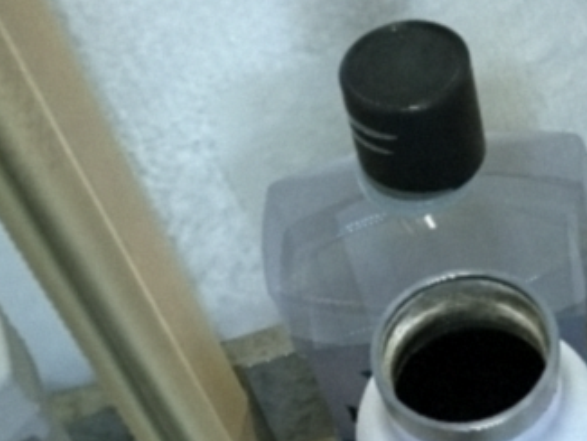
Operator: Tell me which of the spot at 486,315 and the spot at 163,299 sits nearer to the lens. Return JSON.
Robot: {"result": "spot at 486,315"}
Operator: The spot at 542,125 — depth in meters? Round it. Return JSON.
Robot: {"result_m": 0.49}
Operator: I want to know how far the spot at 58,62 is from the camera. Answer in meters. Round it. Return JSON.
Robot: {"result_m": 0.34}
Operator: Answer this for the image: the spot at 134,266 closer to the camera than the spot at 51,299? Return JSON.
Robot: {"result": false}
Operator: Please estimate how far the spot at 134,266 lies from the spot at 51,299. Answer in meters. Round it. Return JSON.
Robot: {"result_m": 0.06}
